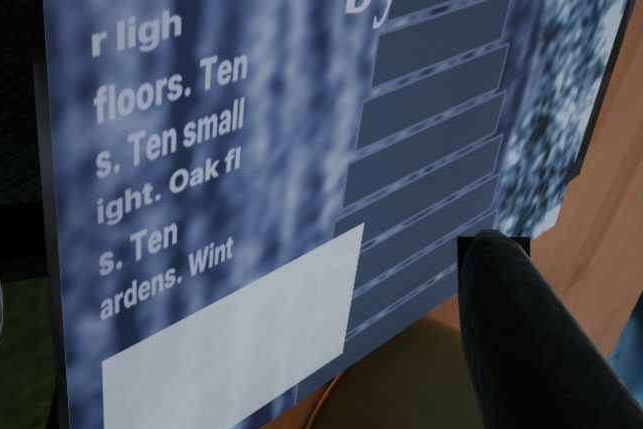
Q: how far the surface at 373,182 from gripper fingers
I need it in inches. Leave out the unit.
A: 4.8
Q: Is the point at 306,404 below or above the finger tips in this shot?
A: below
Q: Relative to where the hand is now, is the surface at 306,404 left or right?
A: right
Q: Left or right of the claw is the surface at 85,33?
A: left
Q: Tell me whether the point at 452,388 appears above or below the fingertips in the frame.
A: below
